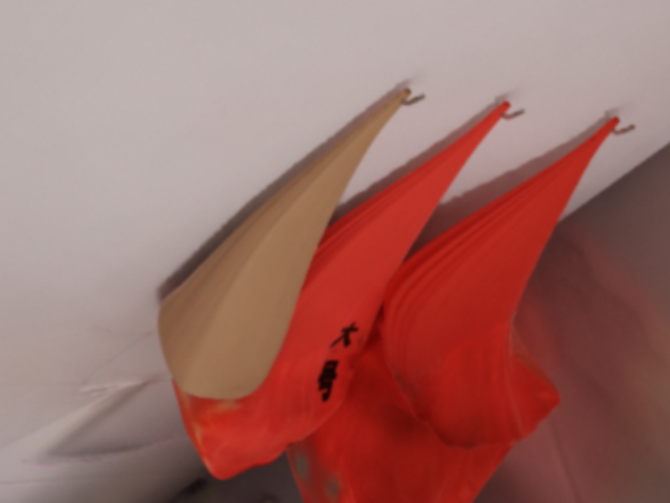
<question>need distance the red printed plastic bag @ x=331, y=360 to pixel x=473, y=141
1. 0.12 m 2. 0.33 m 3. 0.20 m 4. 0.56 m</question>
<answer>2</answer>
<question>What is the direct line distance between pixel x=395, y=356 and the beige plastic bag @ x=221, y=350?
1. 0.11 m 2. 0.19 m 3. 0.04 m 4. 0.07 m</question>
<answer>2</answer>
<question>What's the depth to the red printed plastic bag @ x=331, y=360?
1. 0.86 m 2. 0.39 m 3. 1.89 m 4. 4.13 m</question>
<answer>3</answer>
